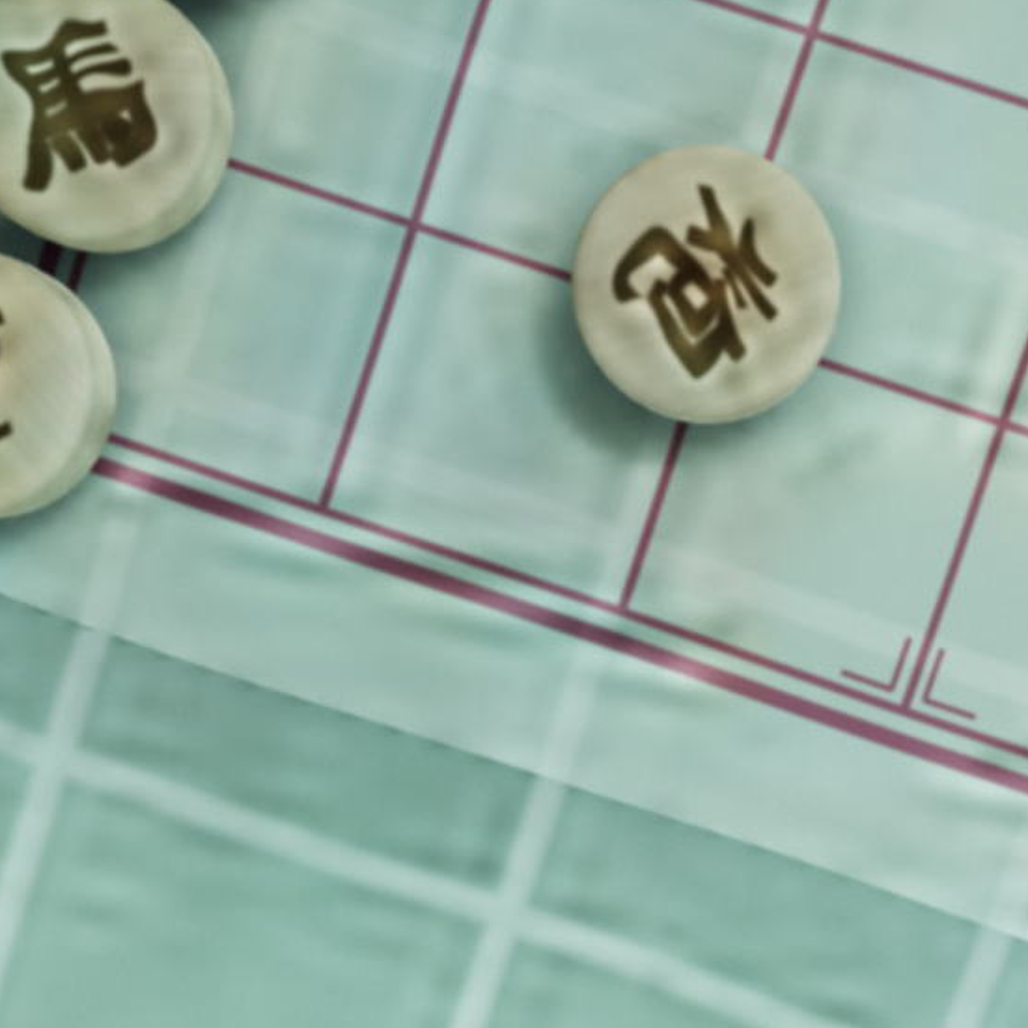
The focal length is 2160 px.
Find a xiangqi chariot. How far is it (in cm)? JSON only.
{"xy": [23, 372], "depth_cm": 20.2}
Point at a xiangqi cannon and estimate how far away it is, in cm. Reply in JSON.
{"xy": [717, 271], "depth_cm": 19.9}
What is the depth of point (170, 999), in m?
0.219
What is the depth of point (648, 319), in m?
0.199
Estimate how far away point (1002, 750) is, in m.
0.213
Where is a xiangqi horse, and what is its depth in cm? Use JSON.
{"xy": [62, 129], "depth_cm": 20.0}
